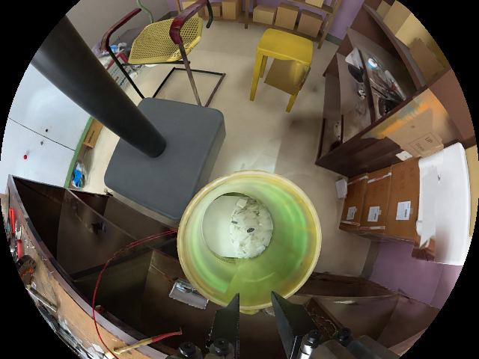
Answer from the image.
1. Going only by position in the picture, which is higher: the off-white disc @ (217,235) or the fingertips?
The off-white disc @ (217,235).
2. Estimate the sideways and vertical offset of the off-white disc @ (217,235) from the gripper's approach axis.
Left: 8.7 centimetres and down: 4.0 centimetres.
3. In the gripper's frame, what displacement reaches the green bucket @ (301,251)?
Right: 12.8 centimetres, down: 4.0 centimetres and forward: 23.1 centimetres.
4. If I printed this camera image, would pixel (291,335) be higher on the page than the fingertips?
No.
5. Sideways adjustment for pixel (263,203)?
Right: 6.7 centimetres.
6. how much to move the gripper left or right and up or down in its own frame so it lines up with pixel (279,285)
Right: 7.6 centimetres and down: 11.4 centimetres.
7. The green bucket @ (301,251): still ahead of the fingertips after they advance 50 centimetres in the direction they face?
No.
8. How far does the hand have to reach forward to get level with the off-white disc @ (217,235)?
Approx. 43.8 centimetres.
